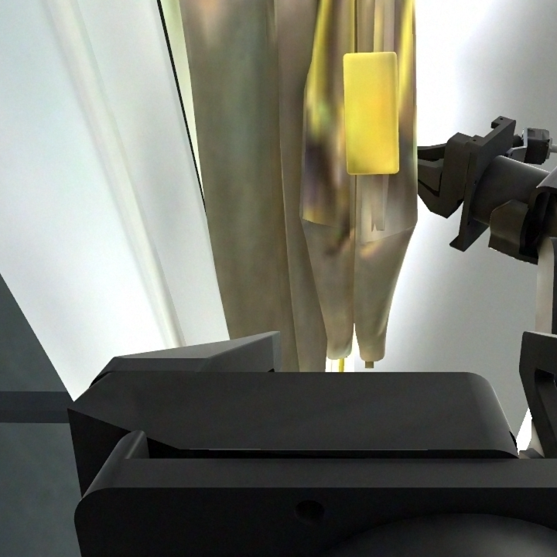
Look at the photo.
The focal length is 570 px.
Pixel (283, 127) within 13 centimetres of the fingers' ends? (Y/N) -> N.
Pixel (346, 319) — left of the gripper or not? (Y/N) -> Y.
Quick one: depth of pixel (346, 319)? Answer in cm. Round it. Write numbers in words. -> Fifty-three centimetres.
